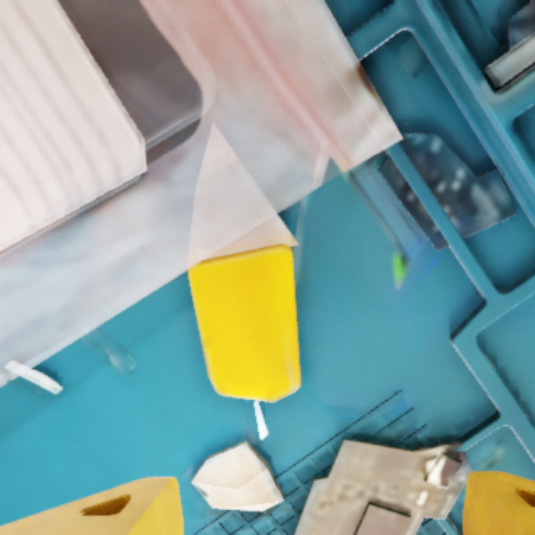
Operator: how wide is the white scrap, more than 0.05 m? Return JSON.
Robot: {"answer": false}
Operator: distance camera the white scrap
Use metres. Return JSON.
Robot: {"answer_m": 0.158}
